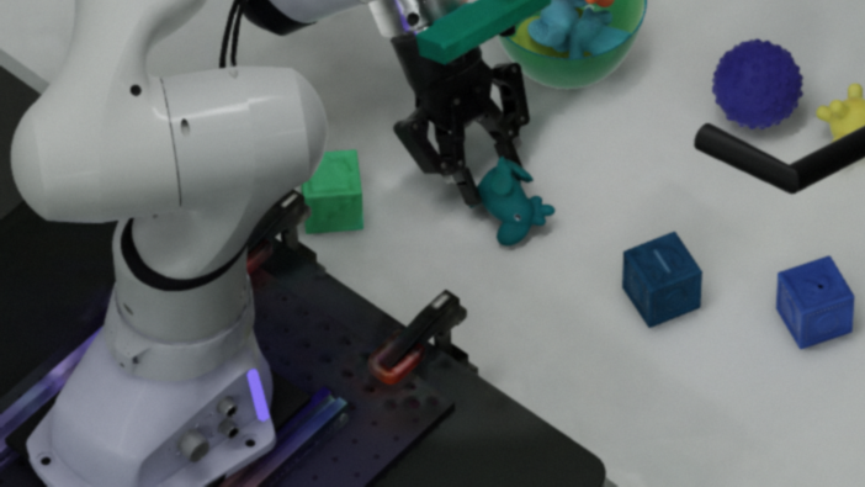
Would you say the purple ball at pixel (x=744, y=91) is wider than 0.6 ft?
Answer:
No.
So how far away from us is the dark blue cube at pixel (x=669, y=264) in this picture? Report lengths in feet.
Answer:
14.4 ft.
